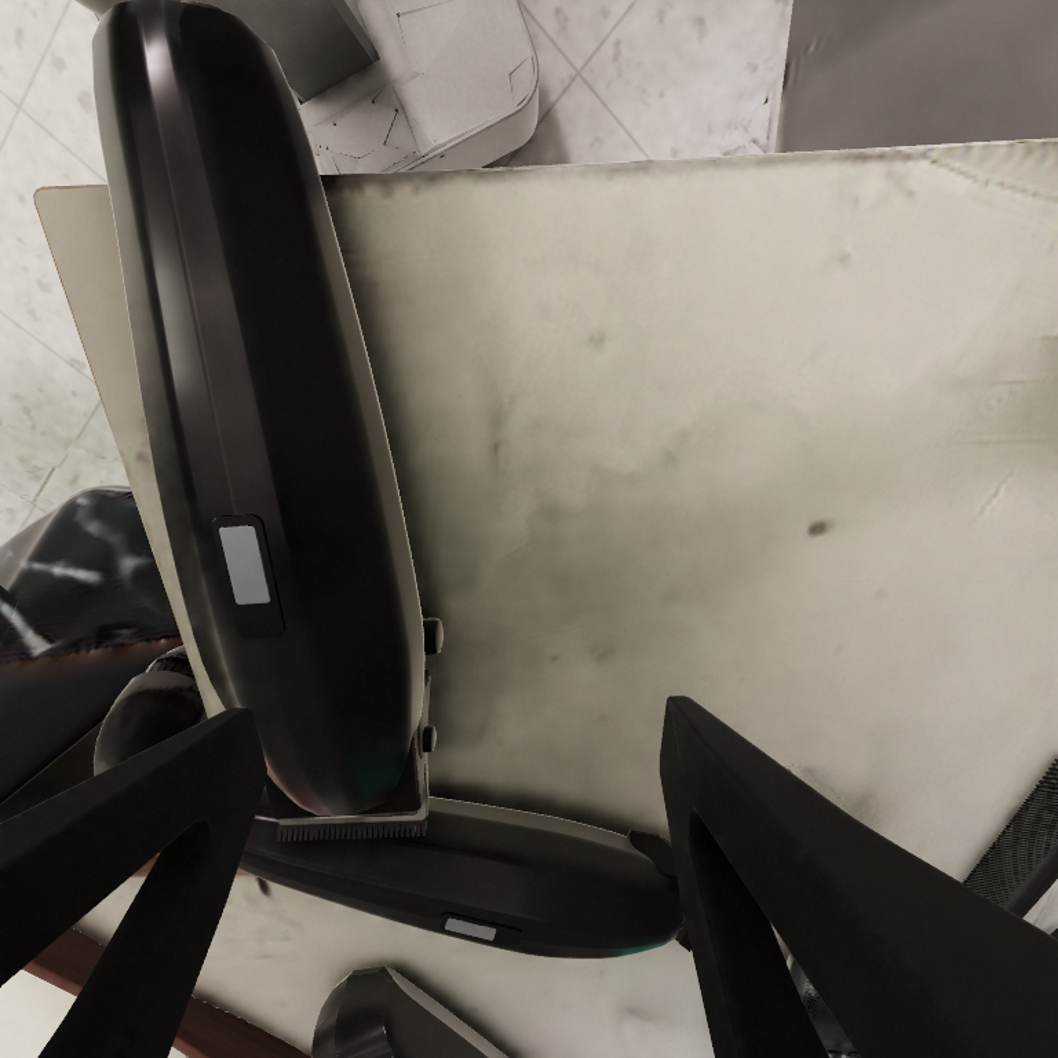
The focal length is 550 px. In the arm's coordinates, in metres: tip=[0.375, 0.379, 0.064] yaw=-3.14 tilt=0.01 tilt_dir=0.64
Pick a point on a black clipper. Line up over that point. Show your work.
Black clipper: pixel (225, 256)
Spot straight below the gripper: (492, 532)
Error right in the image ≈ -0.041 m
Error up in the image ≈ 0.066 m
Image right, in the arm's axes = (cos(yaw), sin(yaw)) = (cos(-3.14), sin(-3.14)) = (-1.000, -0.002)
Image up, in the arm's axes = (-sin(yaw), cos(yaw)) = (0.002, -1.000)
Move = error right × image right + error up × image up = -0.041 × (-1.000, -0.002) + 0.066 × (0.002, -1.000) = (0.041, -0.066) m
New position = tip + move = (0.375, 0.379) + (0.041, -0.066) = (0.416, 0.313) m
Distance to move = √(0.041² + (-0.066)²) = 0.078 m
Lined up before the move (within 0.02 m)? 0.078 ≥ 0.02, so no
